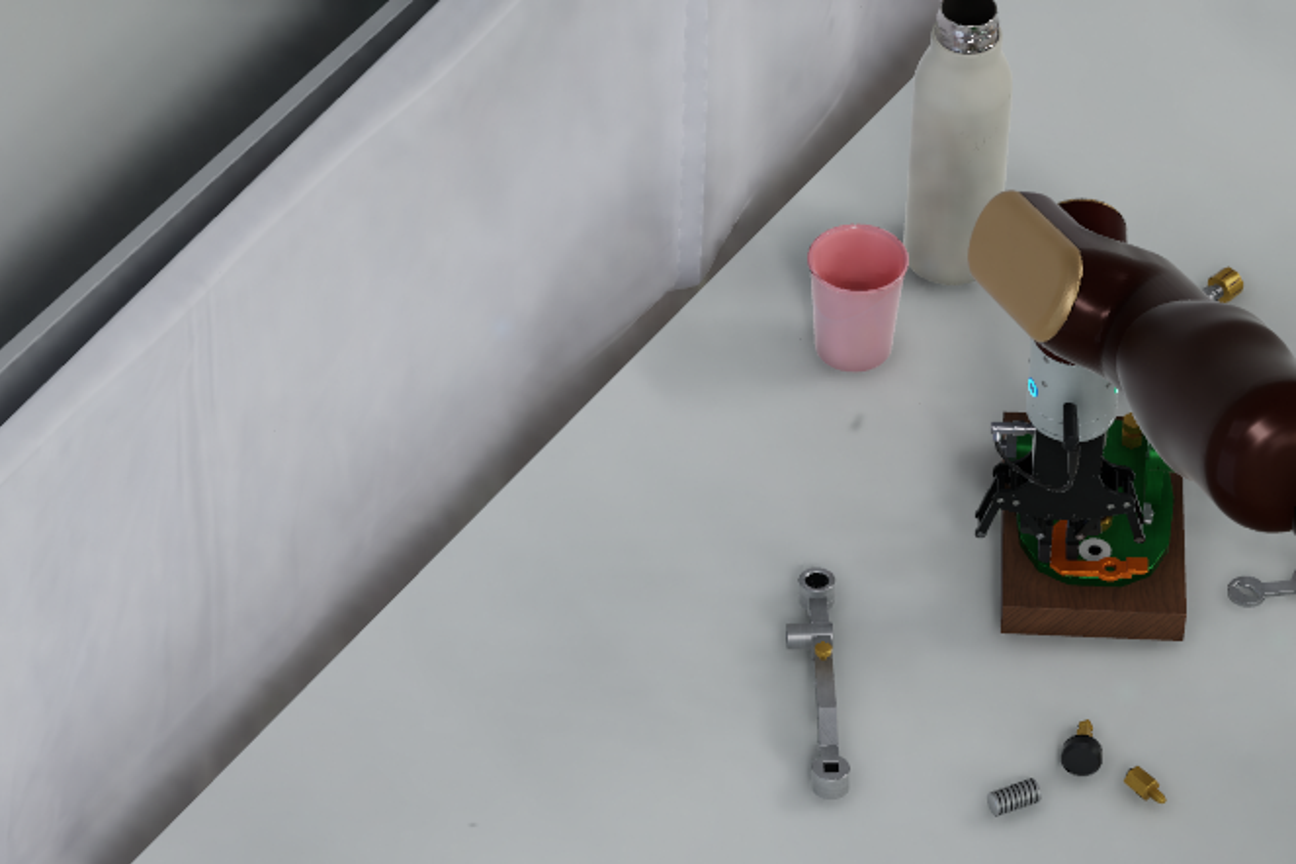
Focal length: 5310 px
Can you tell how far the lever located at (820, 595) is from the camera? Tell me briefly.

Roughly 11 feet from the viewpoint.

